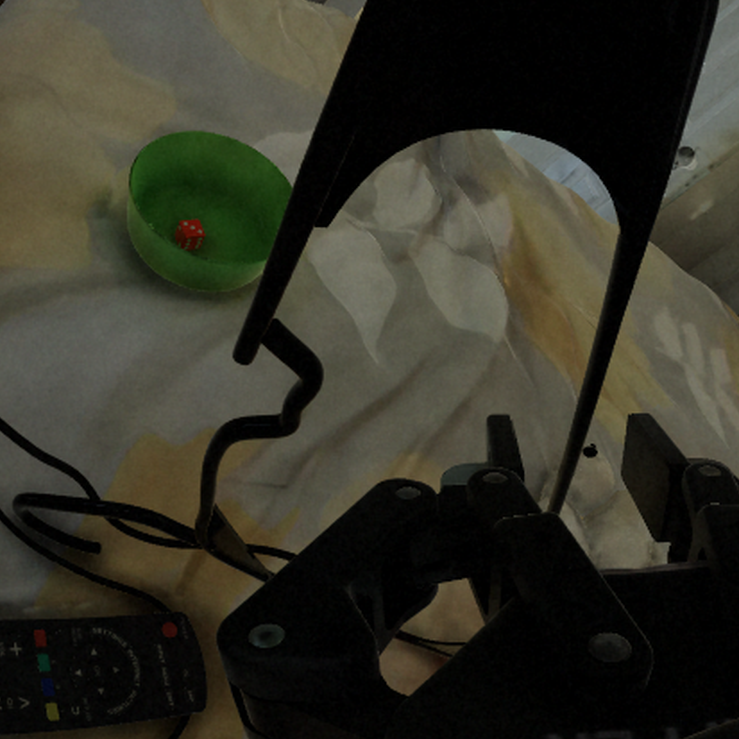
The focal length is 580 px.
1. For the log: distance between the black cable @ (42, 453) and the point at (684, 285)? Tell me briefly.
About 140.7 centimetres.
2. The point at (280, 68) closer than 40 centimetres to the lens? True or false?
False
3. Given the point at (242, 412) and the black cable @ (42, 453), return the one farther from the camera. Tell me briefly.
Looks like the point at (242, 412).
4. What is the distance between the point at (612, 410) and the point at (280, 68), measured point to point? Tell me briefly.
Roughly 55.2 centimetres in a straight line.
